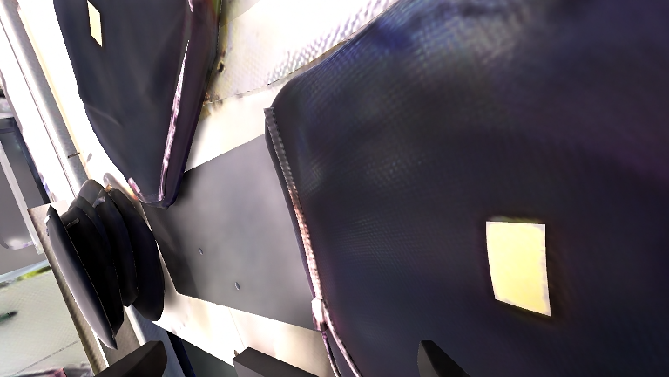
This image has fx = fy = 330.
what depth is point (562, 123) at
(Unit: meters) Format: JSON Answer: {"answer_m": 0.082}
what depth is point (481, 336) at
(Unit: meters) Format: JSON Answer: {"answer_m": 0.122}
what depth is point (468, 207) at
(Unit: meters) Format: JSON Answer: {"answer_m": 0.107}
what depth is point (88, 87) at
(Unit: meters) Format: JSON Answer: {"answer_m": 0.317}
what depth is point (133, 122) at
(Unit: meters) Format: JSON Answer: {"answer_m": 0.291}
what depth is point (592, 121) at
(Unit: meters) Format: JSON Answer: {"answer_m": 0.079}
